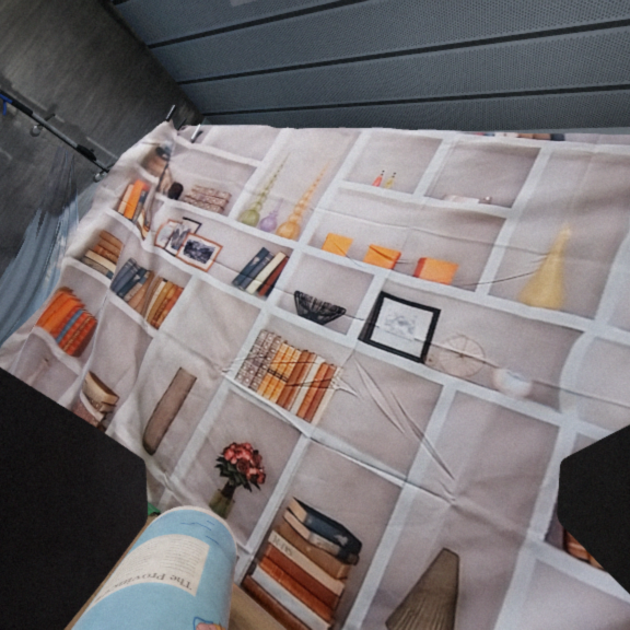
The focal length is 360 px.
* **L/R of the point at (166, 550) w.r.t. gripper:** left
* **lateral correction for the point at (138, 597):** left
* **in-hand camera vertical offset from the gripper axis to the point at (166, 550) (millimetres; positive means down):** 215
